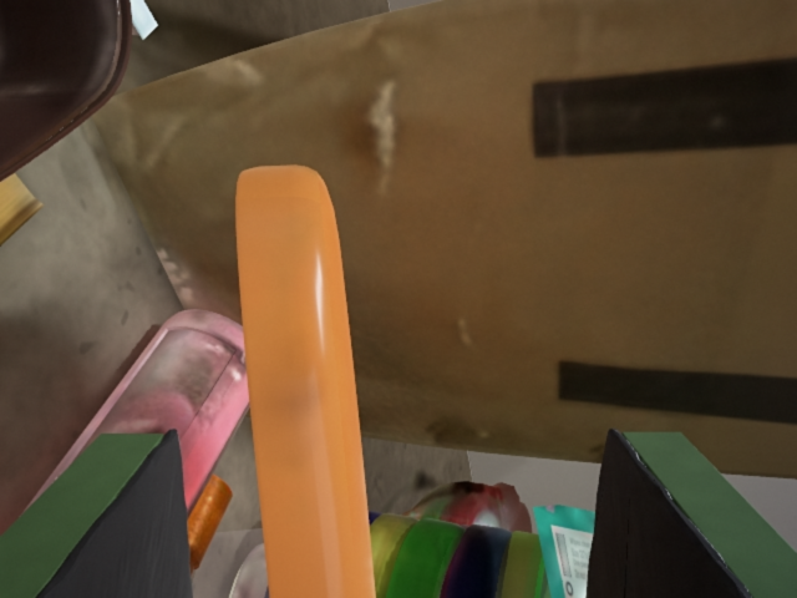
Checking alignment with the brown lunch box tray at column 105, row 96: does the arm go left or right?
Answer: left
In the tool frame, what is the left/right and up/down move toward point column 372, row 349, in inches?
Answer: left 1 inch, down 3 inches
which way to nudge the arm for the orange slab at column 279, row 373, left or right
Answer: left
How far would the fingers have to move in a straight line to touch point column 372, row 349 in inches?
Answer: approximately 14 inches
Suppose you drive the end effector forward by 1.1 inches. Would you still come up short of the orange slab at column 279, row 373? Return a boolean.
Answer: true
